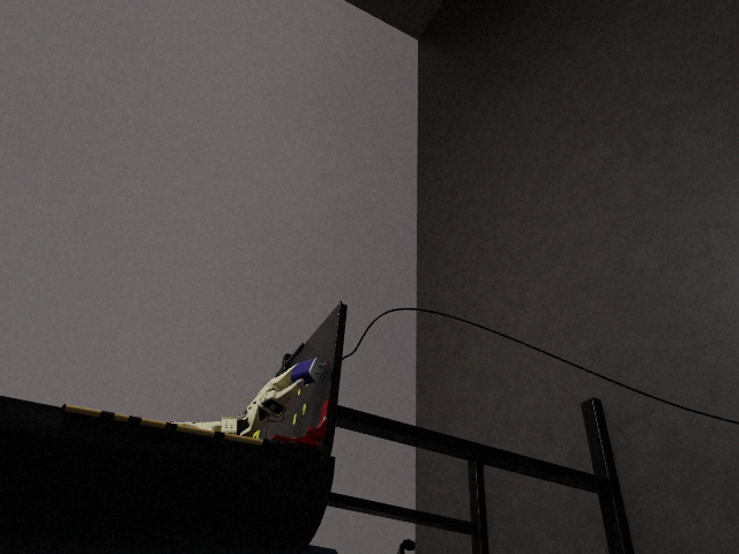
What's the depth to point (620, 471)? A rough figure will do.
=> 124 centimetres
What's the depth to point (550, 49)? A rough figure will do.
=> 216 centimetres
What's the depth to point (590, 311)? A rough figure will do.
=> 149 centimetres
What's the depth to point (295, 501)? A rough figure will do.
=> 86 centimetres
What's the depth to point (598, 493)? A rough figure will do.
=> 124 centimetres
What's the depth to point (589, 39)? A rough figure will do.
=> 193 centimetres
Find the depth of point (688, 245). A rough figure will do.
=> 127 centimetres
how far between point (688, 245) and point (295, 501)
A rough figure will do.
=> 104 centimetres
